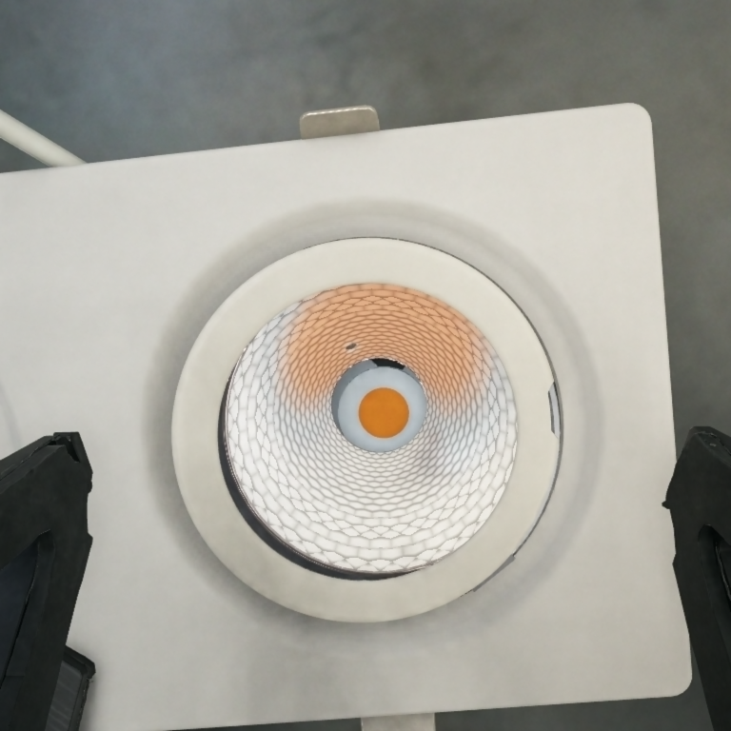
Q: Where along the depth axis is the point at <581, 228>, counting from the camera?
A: ~140 millimetres
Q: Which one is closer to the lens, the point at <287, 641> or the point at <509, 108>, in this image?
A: the point at <287, 641>
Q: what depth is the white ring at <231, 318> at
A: ~134 millimetres
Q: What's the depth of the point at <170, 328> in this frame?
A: ~146 millimetres
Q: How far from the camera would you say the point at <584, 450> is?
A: ~145 millimetres
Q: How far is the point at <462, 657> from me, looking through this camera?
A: ~146 millimetres
